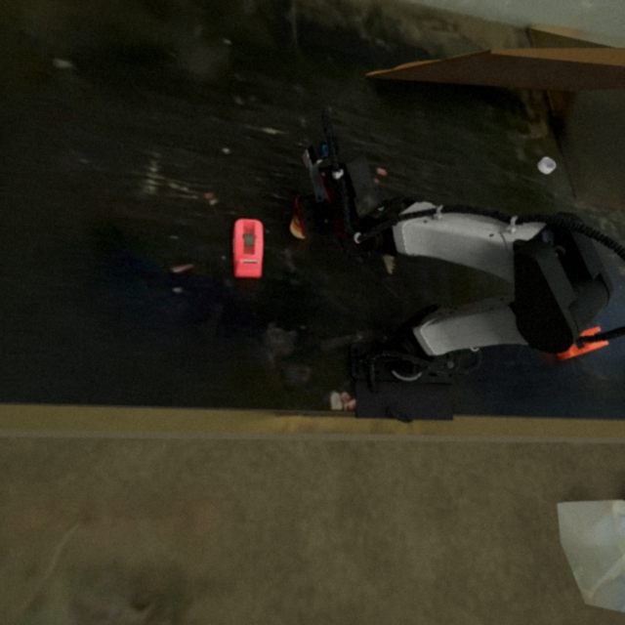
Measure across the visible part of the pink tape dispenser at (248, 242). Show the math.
True size: about 10.6 cm
Edges: (248, 219), (248, 277)
Size in pixels = 277 - 219 = 58 px
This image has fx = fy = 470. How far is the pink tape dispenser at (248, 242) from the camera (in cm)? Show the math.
Depth = focal length * true size / size in pixels = 470 * 10.6 / 58 = 85.9 cm
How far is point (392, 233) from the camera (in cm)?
62.1
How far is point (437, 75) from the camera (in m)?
1.04
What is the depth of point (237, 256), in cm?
84.3
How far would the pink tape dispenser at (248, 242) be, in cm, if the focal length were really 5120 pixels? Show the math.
Depth = focal length * true size / size in pixels = 5120 * 10.6 / 58 = 935.7 cm
